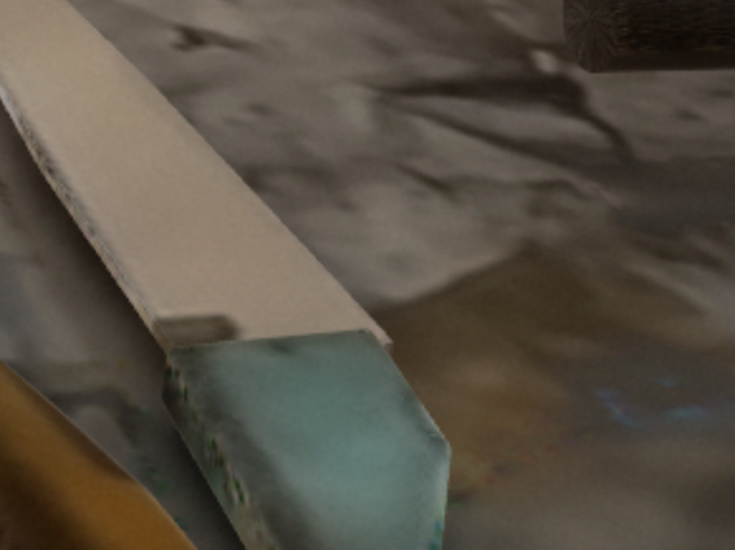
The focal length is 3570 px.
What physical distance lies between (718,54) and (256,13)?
60 mm

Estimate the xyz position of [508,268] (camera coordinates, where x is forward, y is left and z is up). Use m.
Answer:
(0.333, -0.013, 0.001)

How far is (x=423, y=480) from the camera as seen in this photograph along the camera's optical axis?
0.279 meters

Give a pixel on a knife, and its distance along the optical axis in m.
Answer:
(306, 404), 0.287 m

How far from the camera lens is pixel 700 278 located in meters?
0.338

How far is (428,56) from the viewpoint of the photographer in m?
0.376

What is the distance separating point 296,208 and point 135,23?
4.3 cm

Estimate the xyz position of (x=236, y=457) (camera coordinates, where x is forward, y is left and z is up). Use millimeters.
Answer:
(279, 10, -14)

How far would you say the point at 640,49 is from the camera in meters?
0.335

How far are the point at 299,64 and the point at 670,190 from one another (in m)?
0.042

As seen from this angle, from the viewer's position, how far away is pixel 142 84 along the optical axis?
13.61 inches

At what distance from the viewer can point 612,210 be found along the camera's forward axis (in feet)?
1.143

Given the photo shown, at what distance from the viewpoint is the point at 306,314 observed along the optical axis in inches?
12.11

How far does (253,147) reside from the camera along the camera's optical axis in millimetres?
348

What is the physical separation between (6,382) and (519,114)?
0.362 feet
